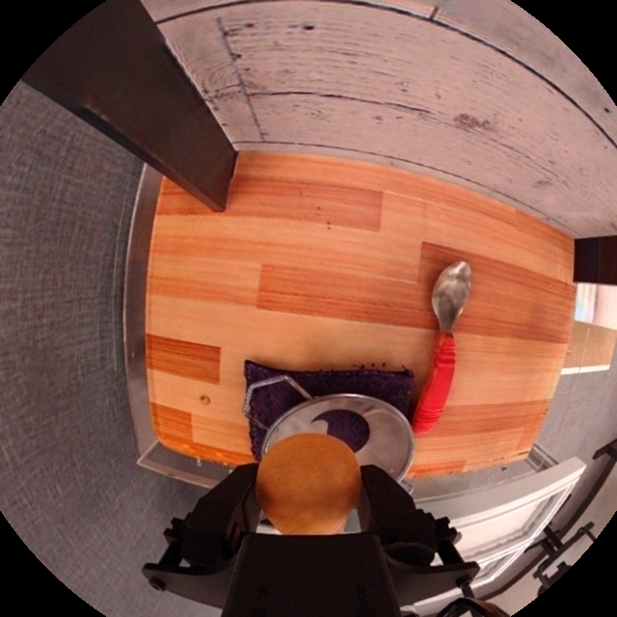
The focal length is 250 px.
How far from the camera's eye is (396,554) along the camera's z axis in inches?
1.71

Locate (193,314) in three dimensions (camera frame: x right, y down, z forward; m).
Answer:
(-0.081, 0.004, 0.166)

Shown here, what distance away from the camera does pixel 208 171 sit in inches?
4.65

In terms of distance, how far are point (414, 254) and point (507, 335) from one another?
109mm

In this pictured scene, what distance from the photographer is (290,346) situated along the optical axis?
0.166m

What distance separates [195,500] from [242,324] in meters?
0.484

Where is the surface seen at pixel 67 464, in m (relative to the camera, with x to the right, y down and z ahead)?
(-0.204, 0.132, 0.114)

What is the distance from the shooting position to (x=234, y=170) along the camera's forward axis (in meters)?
0.153

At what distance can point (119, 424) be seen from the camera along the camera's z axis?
19.9cm

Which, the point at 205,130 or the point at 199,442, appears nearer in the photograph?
the point at 205,130

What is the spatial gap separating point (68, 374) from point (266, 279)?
0.184 m

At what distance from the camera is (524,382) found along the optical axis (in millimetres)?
166

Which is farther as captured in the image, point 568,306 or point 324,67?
point 568,306

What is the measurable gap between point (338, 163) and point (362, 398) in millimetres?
147

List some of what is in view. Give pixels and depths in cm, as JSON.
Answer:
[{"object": "spoon", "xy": [449, 289], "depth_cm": 15.6}, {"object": "chicken", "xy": [330, 484], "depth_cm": 7.8}, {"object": "silver metal container", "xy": [384, 452], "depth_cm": 15.4}]

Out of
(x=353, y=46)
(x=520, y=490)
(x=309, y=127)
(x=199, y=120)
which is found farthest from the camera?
(x=520, y=490)

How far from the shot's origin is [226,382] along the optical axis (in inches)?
6.73

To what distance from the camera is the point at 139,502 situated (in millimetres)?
207
